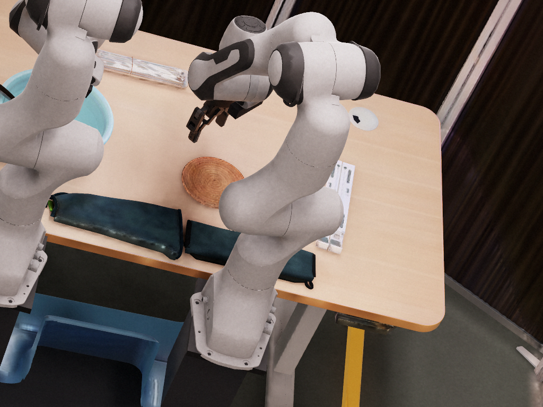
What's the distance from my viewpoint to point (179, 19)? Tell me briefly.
The camera is 5.08 meters from point (179, 19).
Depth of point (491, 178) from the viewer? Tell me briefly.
Around 4.88 meters.
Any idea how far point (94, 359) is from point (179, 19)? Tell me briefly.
1.06 meters or so.
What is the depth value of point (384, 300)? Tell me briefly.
It's about 4.19 meters away.
